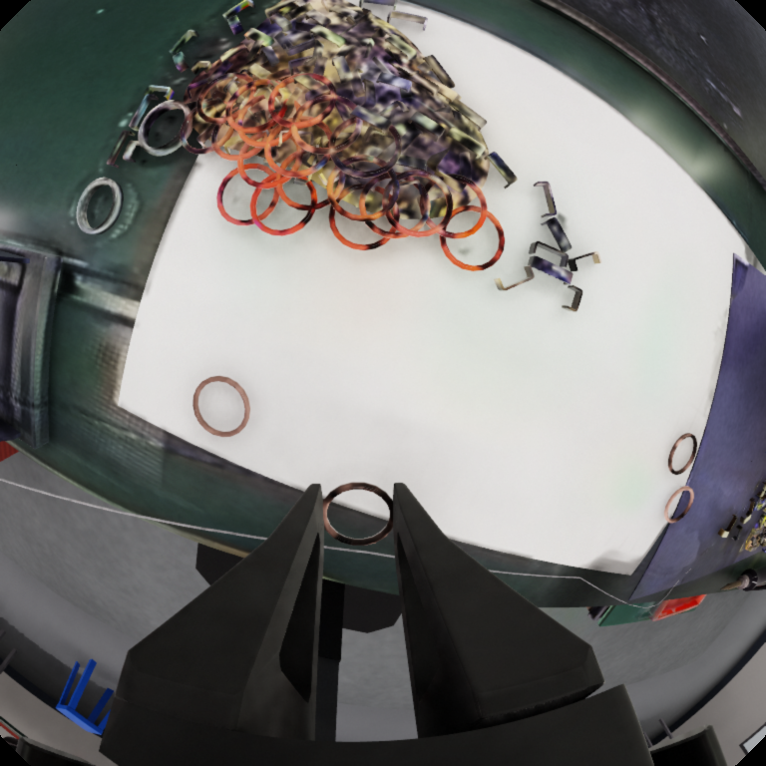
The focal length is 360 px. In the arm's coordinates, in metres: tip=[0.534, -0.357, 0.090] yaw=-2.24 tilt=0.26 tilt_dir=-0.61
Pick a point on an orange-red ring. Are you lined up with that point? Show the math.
Orange-red ring: pixel (467, 266)
Where the gripper would land: (359, 459)
Offset right in the image ~ 0.037 m
Offset up in the image ~ 0.070 m
Image right, in the arm's axes = (cos(yaw), sin(yaw)) = (cos(-2.24), sin(-2.24)) = (-0.620, -0.784)
Image up, in the arm's axes = (-sin(yaw), cos(yaw)) = (0.784, -0.620)
Move = offset right * image right + offset up * image up = 0.037 * (-0.620, -0.784) + 0.070 * (0.784, -0.620) = (0.032, -0.072) m
New position = tip + move = (0.534, -0.357) + (0.032, -0.072) = (0.566, -0.429) m
Distance to move = sqrt(0.032**2 + (-0.072)**2) = 0.079 m
Lined up (within 0.02 m)? 0.079 >= 0.02, so no
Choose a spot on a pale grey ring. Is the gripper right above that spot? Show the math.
Pale grey ring: pixel (144, 138)
Where the gripper would land: (359, 459)
Offset right in the image ~ -0.088 m
Offset up in the image ~ 0.132 m
Image right, in the arm's axes = (cos(yaw), sin(yaw)) = (cos(-2.24), sin(-2.24)) = (-0.620, -0.784)
Image up, in the arm's axes = (-sin(yaw), cos(yaw)) = (0.784, -0.620)
Move = offset right * image right + offset up * image up = -0.088 * (-0.620, -0.784) + 0.132 * (0.784, -0.620) = (0.158, -0.013) m
New position = tip + move = (0.534, -0.357) + (0.158, -0.013) = (0.692, -0.370) m
Distance to move = sqrt(0.158**2 + (-0.013)**2) = 0.159 m
Lined up (within 0.02 m)? 0.159 >= 0.02, so no
